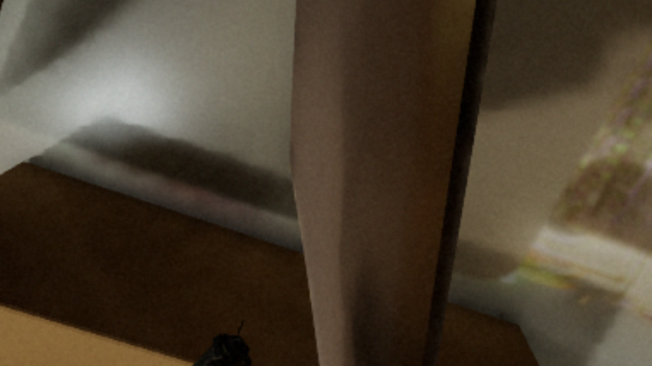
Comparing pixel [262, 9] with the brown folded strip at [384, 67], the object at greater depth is pixel [262, 9].
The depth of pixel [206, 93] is 34.9 cm.
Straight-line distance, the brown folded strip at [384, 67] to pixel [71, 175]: 33.1 cm.
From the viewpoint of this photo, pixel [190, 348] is 25.6 cm away.
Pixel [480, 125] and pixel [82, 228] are 22.7 cm apart.
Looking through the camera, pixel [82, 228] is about 31.6 cm away.
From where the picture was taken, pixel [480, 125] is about 35.0 cm away.
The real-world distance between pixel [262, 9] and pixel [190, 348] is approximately 18.5 cm.
